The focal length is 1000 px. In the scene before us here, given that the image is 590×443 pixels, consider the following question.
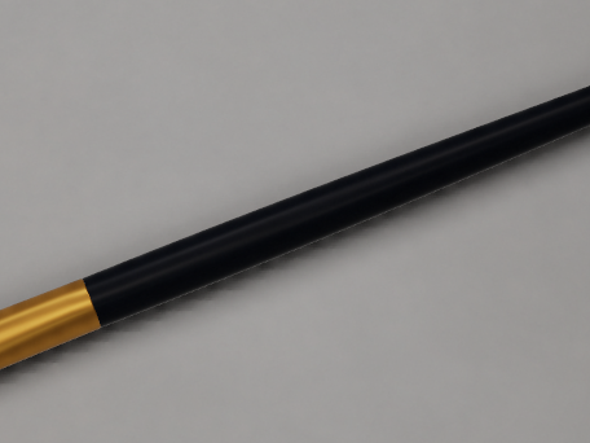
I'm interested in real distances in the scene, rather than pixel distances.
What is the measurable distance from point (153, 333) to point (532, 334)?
0.165 ft

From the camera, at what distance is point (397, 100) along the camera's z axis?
0.157 metres

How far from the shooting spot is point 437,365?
0.135m

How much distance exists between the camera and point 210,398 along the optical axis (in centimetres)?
13.1

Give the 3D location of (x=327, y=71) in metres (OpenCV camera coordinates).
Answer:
(0.005, -0.024, 0.159)

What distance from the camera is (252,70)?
0.522 feet

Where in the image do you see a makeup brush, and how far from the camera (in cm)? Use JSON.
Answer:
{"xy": [272, 227], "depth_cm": 13.7}

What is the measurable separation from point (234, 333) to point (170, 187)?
25 millimetres

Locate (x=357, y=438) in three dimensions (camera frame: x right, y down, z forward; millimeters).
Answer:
(8, 27, 130)

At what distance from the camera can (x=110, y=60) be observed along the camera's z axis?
0.523 feet

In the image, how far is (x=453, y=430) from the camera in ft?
0.429

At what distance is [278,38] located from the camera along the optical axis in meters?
0.163

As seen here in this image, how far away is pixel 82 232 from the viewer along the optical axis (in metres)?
0.143
